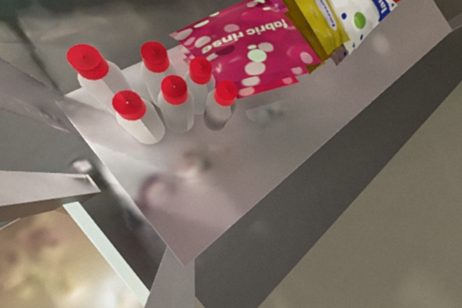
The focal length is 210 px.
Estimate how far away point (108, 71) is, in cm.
25.0
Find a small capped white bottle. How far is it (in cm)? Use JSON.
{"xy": [175, 98], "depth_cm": 25.0}
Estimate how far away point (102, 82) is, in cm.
25.0
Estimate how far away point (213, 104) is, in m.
0.311
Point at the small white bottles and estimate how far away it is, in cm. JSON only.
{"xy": [202, 81], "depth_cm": 29.3}
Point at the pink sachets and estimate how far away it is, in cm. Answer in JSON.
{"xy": [269, 32], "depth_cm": 38.4}
